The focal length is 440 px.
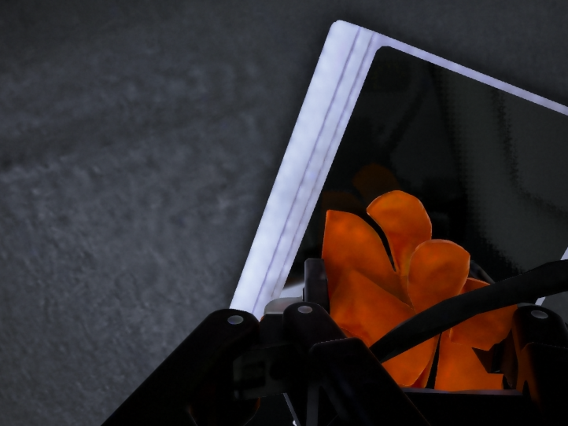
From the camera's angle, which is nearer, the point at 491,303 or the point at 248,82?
the point at 491,303

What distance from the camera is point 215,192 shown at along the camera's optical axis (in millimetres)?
192

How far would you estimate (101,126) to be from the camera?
7.28 inches

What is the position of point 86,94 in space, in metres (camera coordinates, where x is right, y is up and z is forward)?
(-0.080, 0.048, 0.182)

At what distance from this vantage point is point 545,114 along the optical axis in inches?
6.30

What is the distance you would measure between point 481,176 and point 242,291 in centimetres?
10.6

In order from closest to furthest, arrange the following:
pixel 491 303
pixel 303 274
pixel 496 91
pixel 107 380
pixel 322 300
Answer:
pixel 491 303
pixel 322 300
pixel 496 91
pixel 303 274
pixel 107 380

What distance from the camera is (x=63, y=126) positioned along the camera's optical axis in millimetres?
185

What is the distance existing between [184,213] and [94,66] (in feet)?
0.23

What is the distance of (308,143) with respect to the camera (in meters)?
0.17

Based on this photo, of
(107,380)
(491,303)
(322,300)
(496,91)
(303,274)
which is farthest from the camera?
(107,380)

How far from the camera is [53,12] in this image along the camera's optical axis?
0.17 m

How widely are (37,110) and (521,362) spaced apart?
192mm

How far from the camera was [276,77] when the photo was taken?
0.579ft

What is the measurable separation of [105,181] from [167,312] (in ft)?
0.22

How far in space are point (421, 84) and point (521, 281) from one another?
9.3 cm

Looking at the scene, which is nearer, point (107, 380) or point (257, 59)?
point (257, 59)

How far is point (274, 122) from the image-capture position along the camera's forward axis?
182 millimetres

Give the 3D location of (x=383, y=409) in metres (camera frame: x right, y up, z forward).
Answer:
(0.017, -0.034, 0.077)

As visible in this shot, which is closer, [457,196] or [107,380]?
[457,196]

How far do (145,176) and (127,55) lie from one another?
4.9 cm

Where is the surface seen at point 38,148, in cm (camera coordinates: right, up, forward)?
(-10.4, 2.7, 18.9)

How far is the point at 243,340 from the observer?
108 mm
